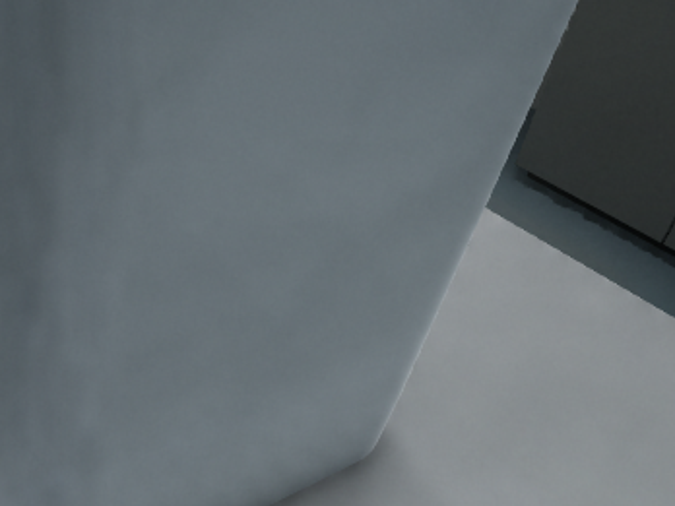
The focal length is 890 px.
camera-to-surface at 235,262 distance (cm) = 25
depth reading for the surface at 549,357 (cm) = 49
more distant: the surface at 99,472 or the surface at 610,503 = surface at 610,503
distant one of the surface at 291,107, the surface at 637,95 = surface at 637,95
